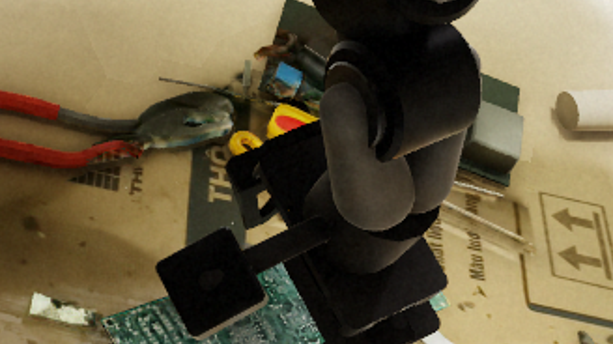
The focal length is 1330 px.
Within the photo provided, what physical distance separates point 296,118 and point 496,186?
162mm

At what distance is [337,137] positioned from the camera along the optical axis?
60.0 centimetres

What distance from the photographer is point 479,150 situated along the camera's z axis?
96.7cm

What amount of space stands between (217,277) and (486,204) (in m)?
0.37

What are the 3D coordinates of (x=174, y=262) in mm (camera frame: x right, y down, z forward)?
(-64, 44, 644)

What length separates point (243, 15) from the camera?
1004 millimetres

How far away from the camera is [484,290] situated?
2.981 feet

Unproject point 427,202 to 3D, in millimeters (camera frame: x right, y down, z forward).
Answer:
(57, 15, 643)

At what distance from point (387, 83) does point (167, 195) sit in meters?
0.31

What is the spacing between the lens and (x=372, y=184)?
617 mm

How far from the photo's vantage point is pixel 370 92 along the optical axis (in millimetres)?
588

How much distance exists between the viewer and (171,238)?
844 millimetres

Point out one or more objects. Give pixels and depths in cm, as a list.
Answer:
- pliers (208,113): 90.9 cm

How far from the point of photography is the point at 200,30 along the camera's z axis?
977 millimetres
